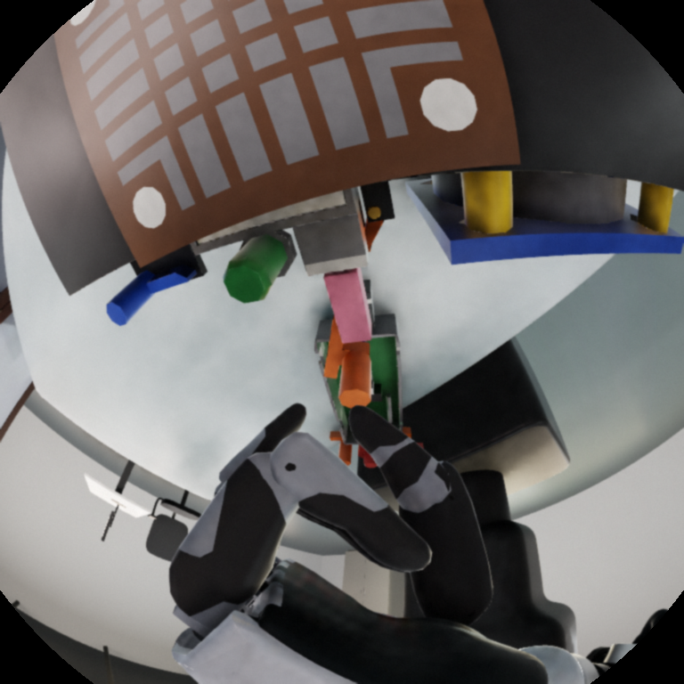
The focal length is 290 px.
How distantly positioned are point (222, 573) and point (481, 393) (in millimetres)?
483

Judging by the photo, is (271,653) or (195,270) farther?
(195,270)

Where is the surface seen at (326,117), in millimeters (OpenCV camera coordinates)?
(-3, -50, 51)

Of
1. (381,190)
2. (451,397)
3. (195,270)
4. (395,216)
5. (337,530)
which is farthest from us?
(451,397)

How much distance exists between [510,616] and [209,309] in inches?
20.19

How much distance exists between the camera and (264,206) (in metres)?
0.07

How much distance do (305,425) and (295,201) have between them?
1.083 ft

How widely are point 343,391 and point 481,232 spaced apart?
9.2 cm

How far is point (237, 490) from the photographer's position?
46 mm

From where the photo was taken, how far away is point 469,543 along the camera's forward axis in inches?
3.19

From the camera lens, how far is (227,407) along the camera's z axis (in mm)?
355

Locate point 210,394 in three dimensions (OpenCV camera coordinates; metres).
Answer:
(-0.167, 0.068, 0.341)

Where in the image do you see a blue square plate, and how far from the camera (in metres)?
(633, 240), 0.063 metres

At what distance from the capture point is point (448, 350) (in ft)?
0.86

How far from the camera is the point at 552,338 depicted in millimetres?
1252

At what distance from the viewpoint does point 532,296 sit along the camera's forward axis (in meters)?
0.22

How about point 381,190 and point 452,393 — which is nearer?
point 381,190

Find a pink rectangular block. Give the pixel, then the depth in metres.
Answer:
(354,329), 0.130 metres

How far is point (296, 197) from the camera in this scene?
6.5 centimetres
